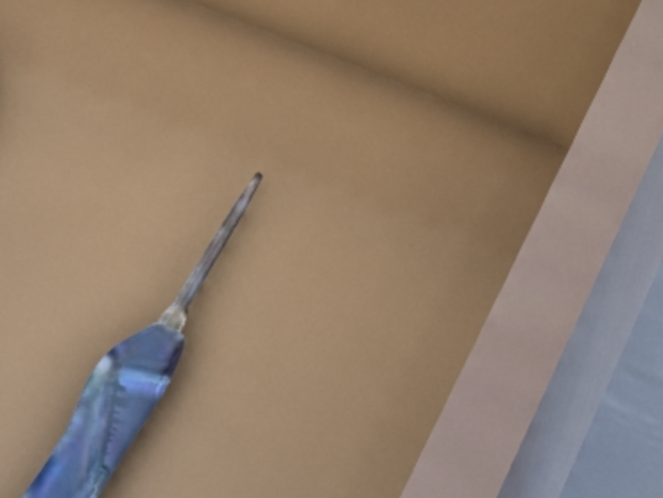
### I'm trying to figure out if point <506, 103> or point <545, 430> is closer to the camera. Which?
point <545, 430>

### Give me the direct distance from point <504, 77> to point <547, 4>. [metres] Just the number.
0.027

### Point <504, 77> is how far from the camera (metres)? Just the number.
0.554

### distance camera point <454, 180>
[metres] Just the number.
0.553

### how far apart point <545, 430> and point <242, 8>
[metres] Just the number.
0.215

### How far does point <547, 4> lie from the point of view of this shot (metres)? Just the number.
0.533

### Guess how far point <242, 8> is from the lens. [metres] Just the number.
0.572

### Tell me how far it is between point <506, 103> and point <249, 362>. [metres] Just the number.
0.092

